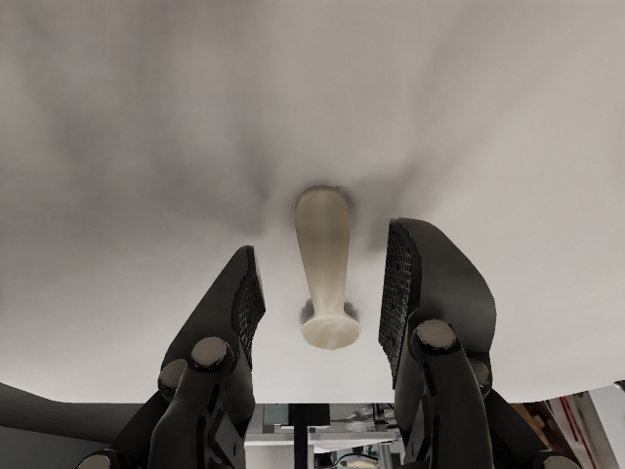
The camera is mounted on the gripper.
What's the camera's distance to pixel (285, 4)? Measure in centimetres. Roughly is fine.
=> Approximately 7 cm.
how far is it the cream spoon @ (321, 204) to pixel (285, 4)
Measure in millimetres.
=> 62 mm
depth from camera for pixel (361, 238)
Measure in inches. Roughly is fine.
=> 6 in or so.
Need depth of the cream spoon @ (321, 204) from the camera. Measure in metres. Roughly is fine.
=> I'd say 0.12 m.
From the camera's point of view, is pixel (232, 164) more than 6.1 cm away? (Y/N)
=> Y
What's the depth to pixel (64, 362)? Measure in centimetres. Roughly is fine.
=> 30 cm from the camera.
